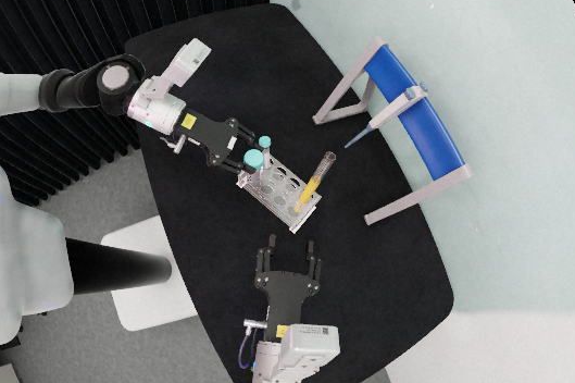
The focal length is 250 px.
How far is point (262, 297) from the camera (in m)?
0.50
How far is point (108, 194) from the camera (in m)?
1.28
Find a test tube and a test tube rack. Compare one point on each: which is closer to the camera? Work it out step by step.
Test tube: at (307, 195), depth ≈ 47.5 cm
Test tube rack: at (278, 201), depth ≈ 54.3 cm
Comparison: 47.5 < 54.3
Closer to the camera: test tube
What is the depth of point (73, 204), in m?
1.23
